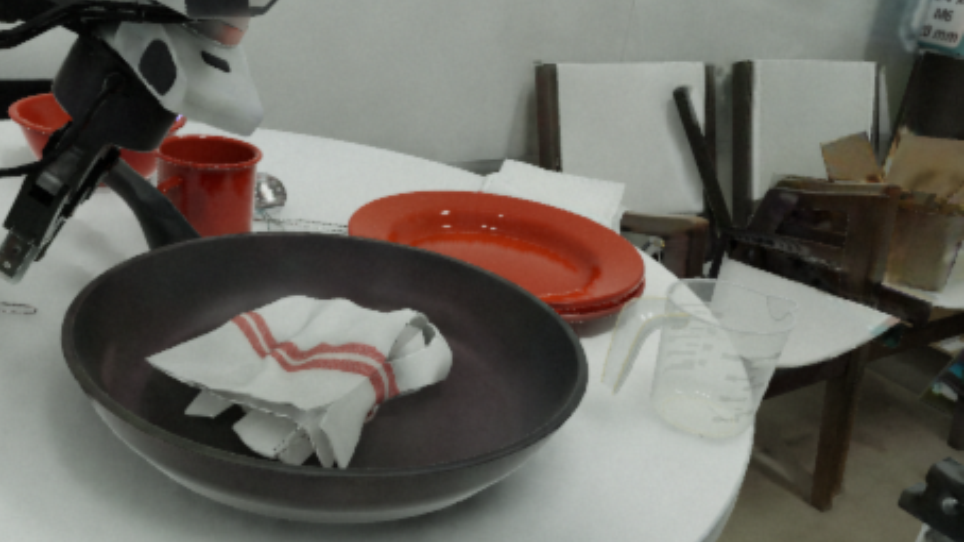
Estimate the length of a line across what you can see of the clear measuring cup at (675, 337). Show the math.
True span ≈ 10.5 cm
Opposite edges: (620, 313), (770, 379)
Span in pixels = √((770 − 620)² + (379 − 313)²) = 164 px
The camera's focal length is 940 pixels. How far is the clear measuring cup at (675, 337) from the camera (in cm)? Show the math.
Distance from the camera = focal length × true span / span in pixels = 940 × 10.5 / 164 = 60.2 cm
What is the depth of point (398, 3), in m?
1.512
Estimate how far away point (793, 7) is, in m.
2.044
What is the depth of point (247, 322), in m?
0.615
